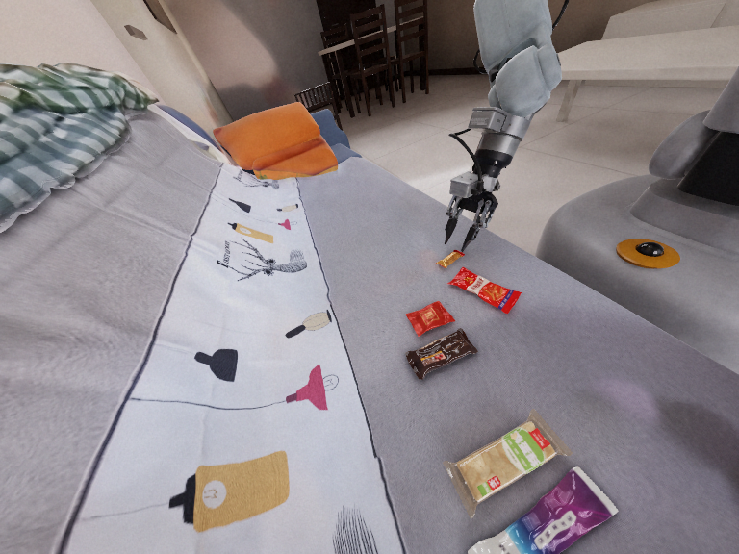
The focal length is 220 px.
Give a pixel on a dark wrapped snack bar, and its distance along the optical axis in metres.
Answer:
[460, 348], 0.368 metres

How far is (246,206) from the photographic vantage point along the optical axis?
0.79 metres

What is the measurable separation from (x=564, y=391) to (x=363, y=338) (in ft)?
1.06

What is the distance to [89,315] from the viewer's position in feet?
0.84

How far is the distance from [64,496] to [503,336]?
1.756 feet

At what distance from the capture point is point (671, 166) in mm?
448

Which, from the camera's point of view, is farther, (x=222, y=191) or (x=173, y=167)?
(x=222, y=191)

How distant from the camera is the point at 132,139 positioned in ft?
1.84

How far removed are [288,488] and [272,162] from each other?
116.6 cm

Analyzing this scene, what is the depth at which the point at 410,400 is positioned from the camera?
0.35 metres

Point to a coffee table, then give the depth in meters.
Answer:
(606, 55), 1.096 meters

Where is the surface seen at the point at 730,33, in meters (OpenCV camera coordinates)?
(1.528, -1.031, 0.913)

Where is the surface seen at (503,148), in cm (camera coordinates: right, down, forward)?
(24.3, -23.3, 39.2)

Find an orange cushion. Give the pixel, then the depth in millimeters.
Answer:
(255, 144), 1051 millimeters

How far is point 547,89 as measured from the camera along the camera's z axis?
0.35 meters

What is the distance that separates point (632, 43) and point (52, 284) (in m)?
2.30

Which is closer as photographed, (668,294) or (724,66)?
(668,294)

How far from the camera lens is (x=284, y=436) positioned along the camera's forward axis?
13.03 inches

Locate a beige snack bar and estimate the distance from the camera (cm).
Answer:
[469,473], 25.8 cm

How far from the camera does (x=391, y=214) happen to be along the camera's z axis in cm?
73.3

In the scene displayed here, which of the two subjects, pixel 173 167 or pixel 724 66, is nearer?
pixel 173 167
